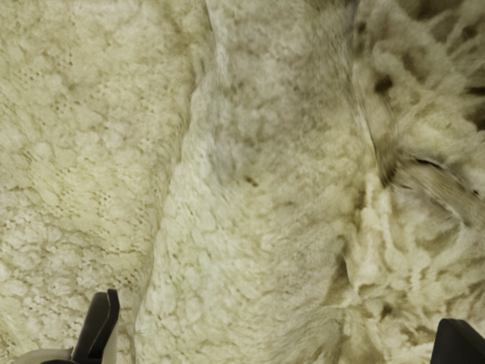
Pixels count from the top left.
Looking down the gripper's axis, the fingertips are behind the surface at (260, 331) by 2.3 in.
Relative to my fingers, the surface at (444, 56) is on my right.
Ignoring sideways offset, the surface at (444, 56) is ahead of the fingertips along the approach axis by 2.2 in.
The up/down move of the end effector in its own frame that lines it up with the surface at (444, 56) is 2.9 in up.
